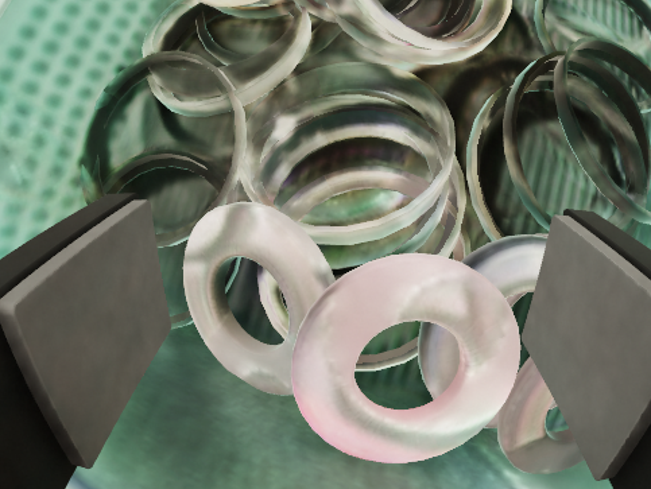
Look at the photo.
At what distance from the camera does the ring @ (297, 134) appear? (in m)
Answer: 0.13 metres
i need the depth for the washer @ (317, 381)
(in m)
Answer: 0.09 metres
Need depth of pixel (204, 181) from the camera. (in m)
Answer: 0.15 metres
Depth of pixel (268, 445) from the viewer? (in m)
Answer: 0.10 metres
